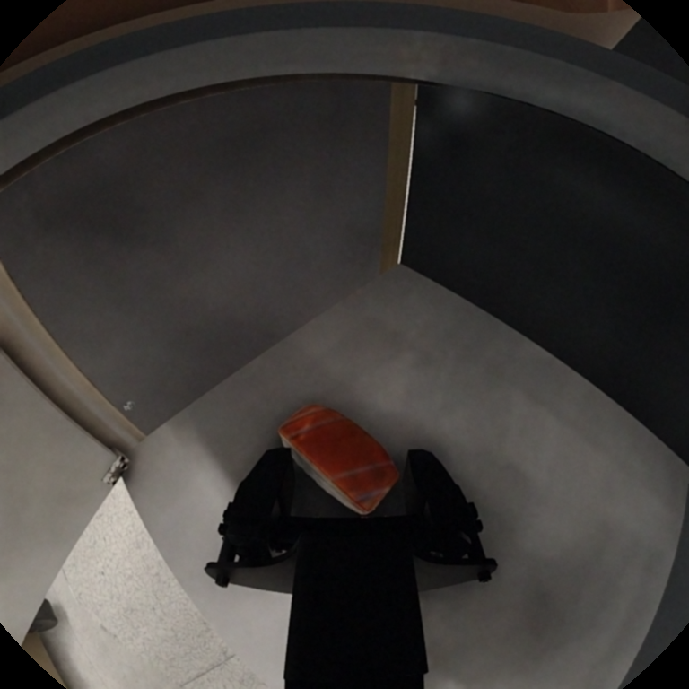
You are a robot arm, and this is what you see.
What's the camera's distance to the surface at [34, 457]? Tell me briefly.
Roughly 7.9 centimetres from the viewpoint.
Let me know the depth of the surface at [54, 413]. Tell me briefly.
8.9 centimetres.
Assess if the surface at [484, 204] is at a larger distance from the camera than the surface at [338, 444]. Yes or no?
yes
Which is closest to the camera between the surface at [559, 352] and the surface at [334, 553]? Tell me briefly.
The closer one is the surface at [334, 553].
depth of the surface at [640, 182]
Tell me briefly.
Approximately 8.9 centimetres.
